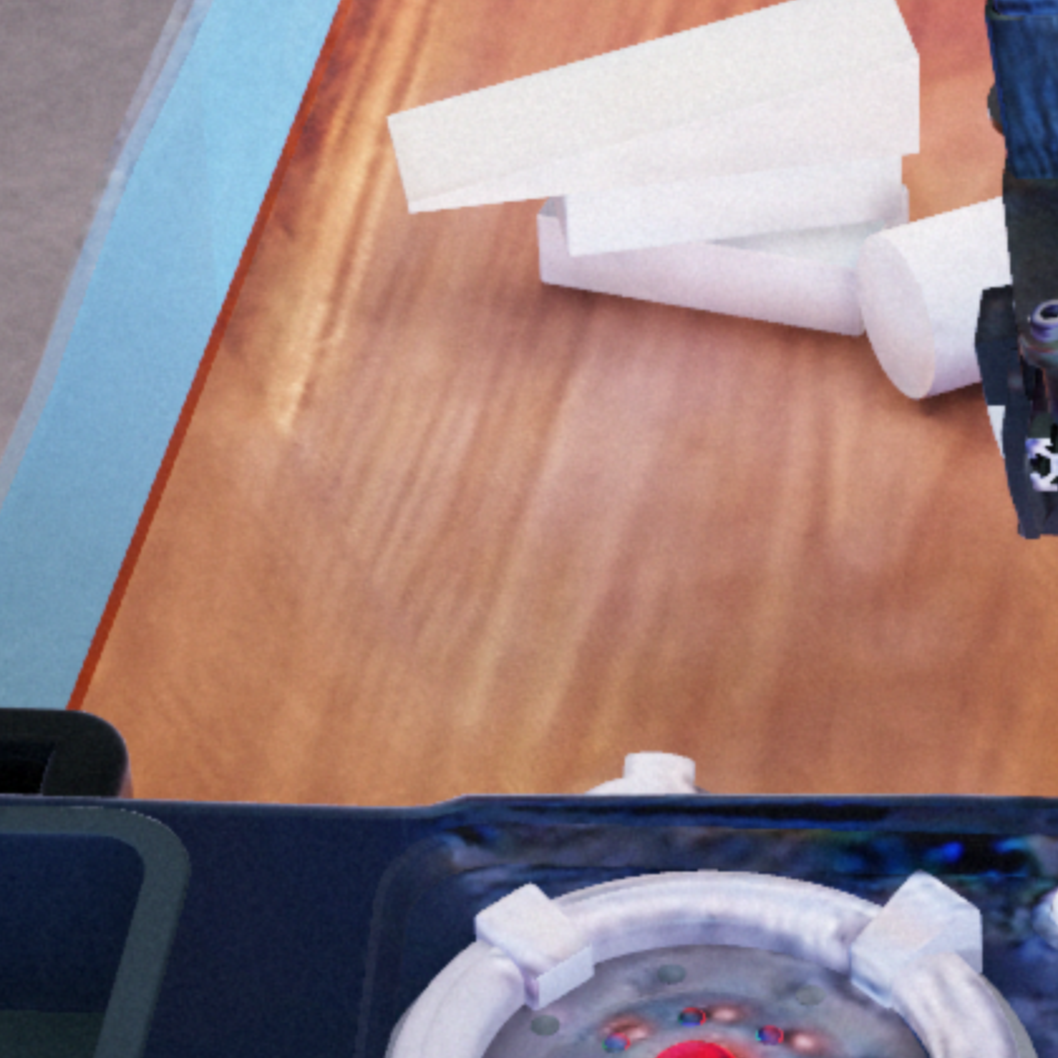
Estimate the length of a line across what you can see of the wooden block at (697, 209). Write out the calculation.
Actual span ~ 6.1 cm
Endpoints: (559, 226), (901, 186)
Span in the image = sqrt((901 - 559)**2 + (226 - 186)**2) = 344 px
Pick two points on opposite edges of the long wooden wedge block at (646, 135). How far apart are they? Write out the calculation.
Actual span ~ 9.2 cm
Endpoints: (408, 204), (919, 58)
Span in the image = sqrt((919 - 408)**2 + (204 - 58)**2) = 531 px
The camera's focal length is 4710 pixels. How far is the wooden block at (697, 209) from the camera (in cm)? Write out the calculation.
Distance from the camera = focal length * actual span / span in the image = 4710 * 6.1 / 344 = 83.5 cm
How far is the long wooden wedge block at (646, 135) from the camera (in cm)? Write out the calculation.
Distance from the camera = focal length * actual span / span in the image = 4710 * 9.2 / 531 = 81.6 cm
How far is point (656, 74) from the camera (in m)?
0.83
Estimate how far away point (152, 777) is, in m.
0.74
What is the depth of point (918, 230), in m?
0.81
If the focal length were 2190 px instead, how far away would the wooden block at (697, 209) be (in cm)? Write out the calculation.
Distance from the camera = focal length * actual span / span in the image = 2190 * 6.1 / 344 = 38.8 cm
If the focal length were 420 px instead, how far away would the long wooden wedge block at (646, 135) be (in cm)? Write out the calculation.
Distance from the camera = focal length * actual span / span in the image = 420 * 9.2 / 531 = 7.3 cm
